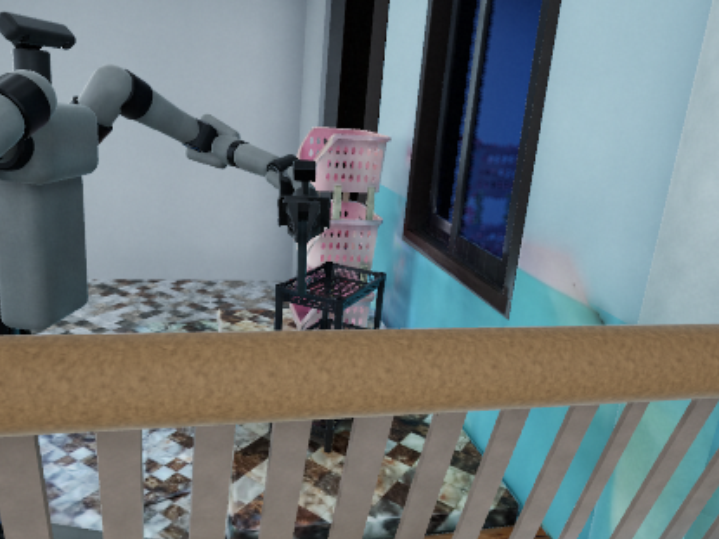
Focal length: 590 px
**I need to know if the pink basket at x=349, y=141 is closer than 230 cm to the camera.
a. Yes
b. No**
a.

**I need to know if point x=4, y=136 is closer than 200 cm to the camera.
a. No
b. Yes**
b.

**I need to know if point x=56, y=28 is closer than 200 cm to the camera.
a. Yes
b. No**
a.

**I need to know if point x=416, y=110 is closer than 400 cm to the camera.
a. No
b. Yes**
b.

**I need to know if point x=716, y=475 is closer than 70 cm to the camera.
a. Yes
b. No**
a.

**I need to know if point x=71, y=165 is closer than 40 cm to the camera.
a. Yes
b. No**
b.

